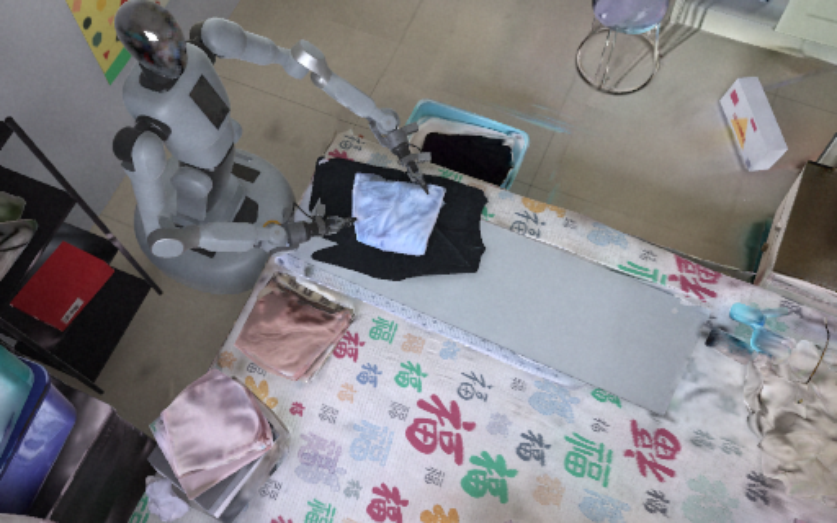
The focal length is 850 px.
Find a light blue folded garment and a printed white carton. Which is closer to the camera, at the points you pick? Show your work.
Light blue folded garment: pixel (401, 219), depth ≈ 290.3 cm
Printed white carton: pixel (757, 156), depth ≈ 337.9 cm
Depths: 290.3 < 337.9
Answer: light blue folded garment
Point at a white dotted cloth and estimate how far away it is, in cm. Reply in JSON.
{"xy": [484, 348], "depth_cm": 276.7}
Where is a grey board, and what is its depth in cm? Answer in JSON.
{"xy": [558, 334], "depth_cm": 278.1}
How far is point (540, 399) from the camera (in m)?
2.70
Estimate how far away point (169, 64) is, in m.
2.26
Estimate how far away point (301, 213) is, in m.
3.00
